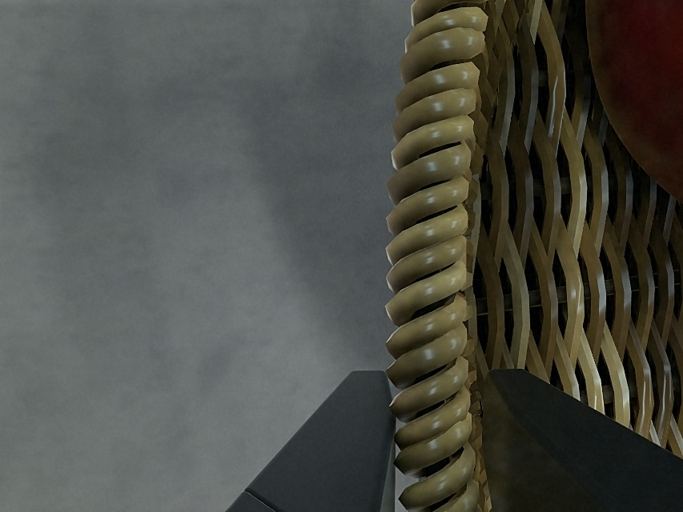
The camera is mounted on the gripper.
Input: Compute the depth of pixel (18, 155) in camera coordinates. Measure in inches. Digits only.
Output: 7.9
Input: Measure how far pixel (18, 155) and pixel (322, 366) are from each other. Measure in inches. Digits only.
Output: 3.3
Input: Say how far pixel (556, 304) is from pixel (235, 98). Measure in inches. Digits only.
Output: 4.2
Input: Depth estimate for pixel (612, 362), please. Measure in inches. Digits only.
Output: 6.1
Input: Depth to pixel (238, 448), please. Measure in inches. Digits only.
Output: 8.7
